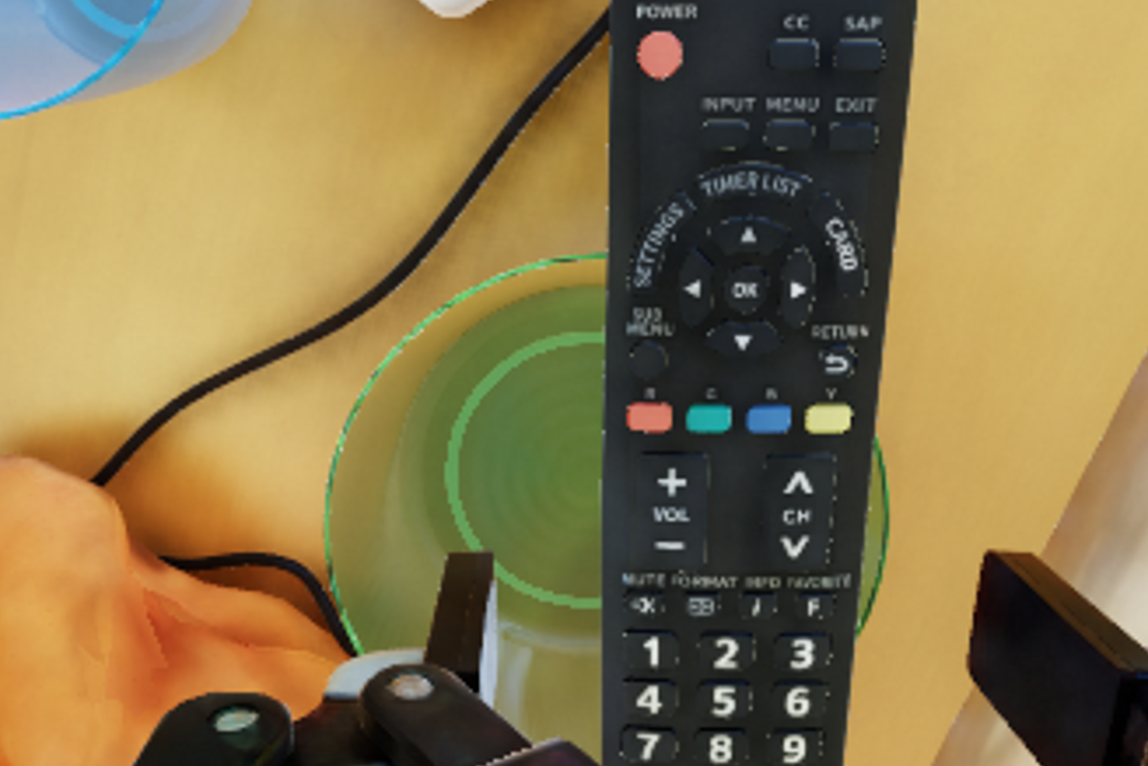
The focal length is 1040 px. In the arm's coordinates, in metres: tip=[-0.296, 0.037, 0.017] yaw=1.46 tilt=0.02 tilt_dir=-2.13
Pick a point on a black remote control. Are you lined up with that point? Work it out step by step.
Black remote control: pixel (719, 134)
Spot straight below the gripper: (700, 526)
Gap right in the picture ≈ 0.000 m
Gap up in the picture ≈ 0.069 m
Picture right, in the arm's axes = (cos(yaw), sin(yaw)) = (cos(1.46), sin(1.46)) = (0.111, 0.994)
Picture up, in the arm's axes = (-sin(yaw), cos(yaw)) = (-0.994, 0.111)
Move = gap right * picture right + gap up * picture up = 0.000 * (0.111, 0.994) + 0.069 * (-0.994, 0.111) = (-0.069, 0.008) m
New position = tip + move = (-0.296, 0.037) + (-0.069, 0.008) = (-0.365, 0.045) m
Distance to move = sqrt((-0.069)^2 + 0.008^2) = 0.069 m
Lined up (within 0.02 m)? 0.069 >= 0.02, so no
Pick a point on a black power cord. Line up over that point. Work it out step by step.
Black power cord: pixel (348, 313)
Spot straight below the gripper: (700, 526)
Gap right in the picture ≈ -0.074 m
Gap up in the picture ≈ 0.030 m
Picture right, in the arm's axes = (cos(yaw), sin(yaw)) = (cos(1.46), sin(1.46)) = (0.111, 0.994)
Picture up, in the arm's axes = (-sin(yaw), cos(yaw)) = (-0.994, 0.111)
Move = gap right * picture right + gap up * picture up = -0.074 * (0.111, 0.994) + 0.030 * (-0.994, 0.111) = (-0.038, -0.070) m
New position = tip + move = (-0.296, 0.037) + (-0.038, -0.070) = (-0.334, -0.033) m
Distance to move = sqrt((-0.038)^2 + (-0.070)^2) = 0.080 m
Lined up before the move (within 0.02 m)? 0.080 >= 0.02, so no
